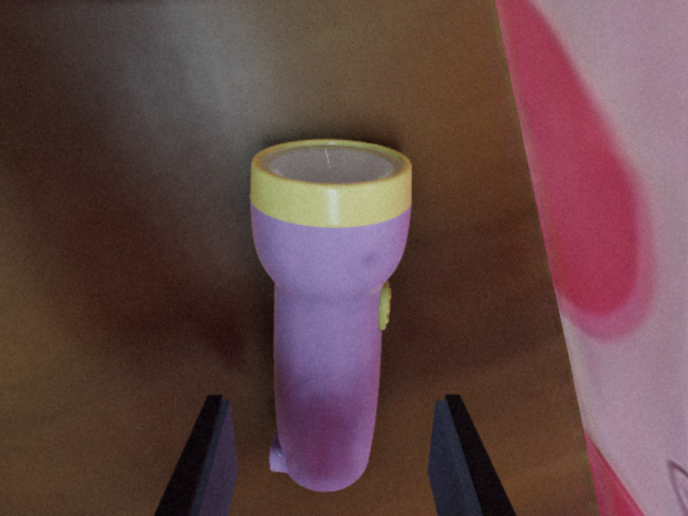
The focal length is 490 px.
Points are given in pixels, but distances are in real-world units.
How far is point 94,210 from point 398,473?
17.2cm

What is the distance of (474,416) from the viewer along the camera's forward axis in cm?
21.9

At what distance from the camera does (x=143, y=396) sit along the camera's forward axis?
181mm

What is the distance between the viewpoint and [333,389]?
14.7 cm

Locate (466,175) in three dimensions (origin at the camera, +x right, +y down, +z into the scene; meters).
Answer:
(0.042, -0.028, 0.169)

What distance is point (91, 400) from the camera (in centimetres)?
17.7

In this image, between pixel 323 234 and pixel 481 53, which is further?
pixel 481 53

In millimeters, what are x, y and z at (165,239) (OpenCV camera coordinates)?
(-59, -6, 157)

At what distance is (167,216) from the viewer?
6.07 inches

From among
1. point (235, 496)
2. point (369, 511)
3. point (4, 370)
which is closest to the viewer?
point (4, 370)

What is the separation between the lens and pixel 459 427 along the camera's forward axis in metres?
0.128

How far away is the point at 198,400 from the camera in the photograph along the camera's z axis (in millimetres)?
186

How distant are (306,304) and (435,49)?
87 millimetres

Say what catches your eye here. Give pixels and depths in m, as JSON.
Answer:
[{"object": "purple flashlight", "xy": [328, 283], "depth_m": 0.125}]

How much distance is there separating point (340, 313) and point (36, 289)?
10.2 centimetres

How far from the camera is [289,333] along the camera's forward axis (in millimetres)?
143

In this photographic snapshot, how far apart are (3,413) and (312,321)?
125 mm

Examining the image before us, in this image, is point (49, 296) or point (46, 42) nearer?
point (46, 42)
